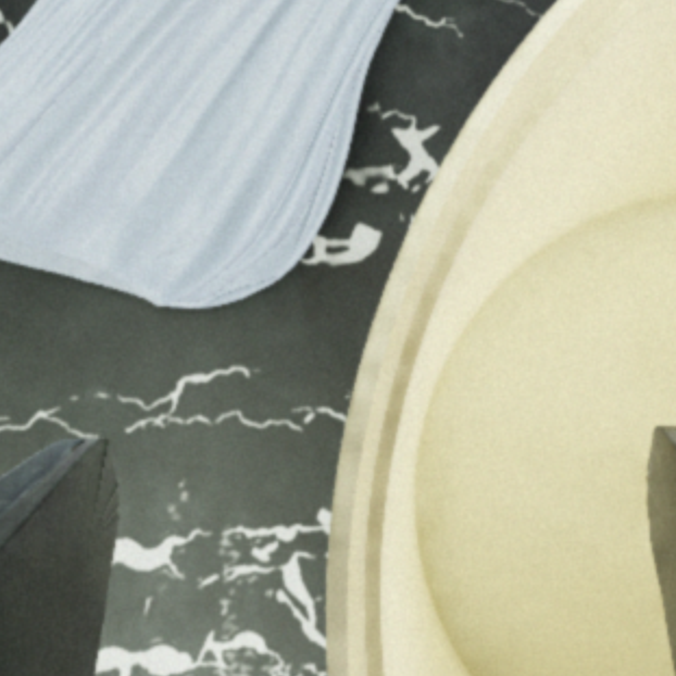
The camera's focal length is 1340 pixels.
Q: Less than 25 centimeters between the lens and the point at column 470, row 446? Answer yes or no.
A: No.
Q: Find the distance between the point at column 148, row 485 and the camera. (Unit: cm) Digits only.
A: 41.8
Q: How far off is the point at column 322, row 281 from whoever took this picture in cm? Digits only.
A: 42.1
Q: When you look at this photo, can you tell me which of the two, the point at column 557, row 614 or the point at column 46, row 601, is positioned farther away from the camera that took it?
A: point at column 557, row 614
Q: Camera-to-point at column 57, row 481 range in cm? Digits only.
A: 12.9
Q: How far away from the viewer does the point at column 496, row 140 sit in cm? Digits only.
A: 18.0
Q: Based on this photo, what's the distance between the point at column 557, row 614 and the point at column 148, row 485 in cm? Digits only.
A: 13.3
